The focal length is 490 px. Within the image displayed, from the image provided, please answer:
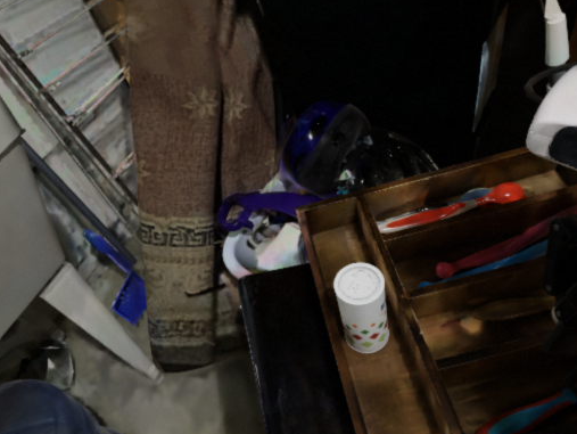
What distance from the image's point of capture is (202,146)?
1.099 m

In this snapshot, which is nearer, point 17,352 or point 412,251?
point 412,251

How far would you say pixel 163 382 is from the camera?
1227 mm

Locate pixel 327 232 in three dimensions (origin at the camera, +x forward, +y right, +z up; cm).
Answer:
(56.3, 4.5, -1.9)

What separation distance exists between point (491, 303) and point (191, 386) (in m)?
0.926

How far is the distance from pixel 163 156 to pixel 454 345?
0.829 m

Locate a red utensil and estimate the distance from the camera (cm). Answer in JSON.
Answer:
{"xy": [488, 256], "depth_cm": 48.9}

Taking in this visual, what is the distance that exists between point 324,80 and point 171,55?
0.386 meters

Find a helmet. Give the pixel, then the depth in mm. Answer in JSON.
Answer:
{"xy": [326, 136], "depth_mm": 961}

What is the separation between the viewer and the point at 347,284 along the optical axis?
409 millimetres

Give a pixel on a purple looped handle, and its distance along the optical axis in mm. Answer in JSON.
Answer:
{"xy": [285, 198], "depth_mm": 1100}

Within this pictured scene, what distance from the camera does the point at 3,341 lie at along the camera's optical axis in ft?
4.076

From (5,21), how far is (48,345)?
30.55 inches

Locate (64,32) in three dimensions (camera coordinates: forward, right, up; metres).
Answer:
(1.225, -0.559, 0.459)

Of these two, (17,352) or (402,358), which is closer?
(402,358)

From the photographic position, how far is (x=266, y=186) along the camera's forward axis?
1152mm

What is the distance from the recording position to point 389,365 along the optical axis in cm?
44.5

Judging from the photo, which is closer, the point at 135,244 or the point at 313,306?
the point at 313,306

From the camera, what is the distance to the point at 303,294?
0.516 meters

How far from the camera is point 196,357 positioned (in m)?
1.226

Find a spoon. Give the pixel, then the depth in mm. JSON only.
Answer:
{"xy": [385, 218], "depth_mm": 554}

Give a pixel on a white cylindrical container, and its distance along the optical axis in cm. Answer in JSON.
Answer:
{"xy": [369, 300], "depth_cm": 39.3}
